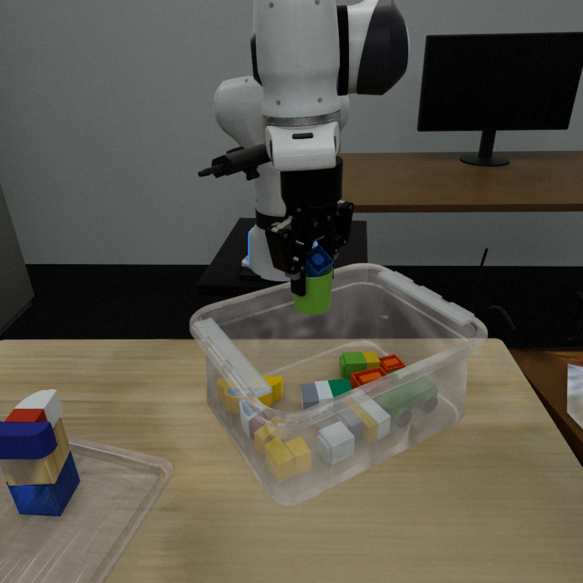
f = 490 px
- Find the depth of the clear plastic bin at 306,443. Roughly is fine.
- 52 centimetres.
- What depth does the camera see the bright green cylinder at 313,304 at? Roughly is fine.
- 65 centimetres.
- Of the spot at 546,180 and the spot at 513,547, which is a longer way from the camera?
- The spot at 546,180.
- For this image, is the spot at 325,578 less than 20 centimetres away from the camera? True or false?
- False.
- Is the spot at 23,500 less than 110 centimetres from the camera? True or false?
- True.
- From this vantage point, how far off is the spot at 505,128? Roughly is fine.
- 199 centimetres.
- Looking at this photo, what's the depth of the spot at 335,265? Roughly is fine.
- 111 centimetres.
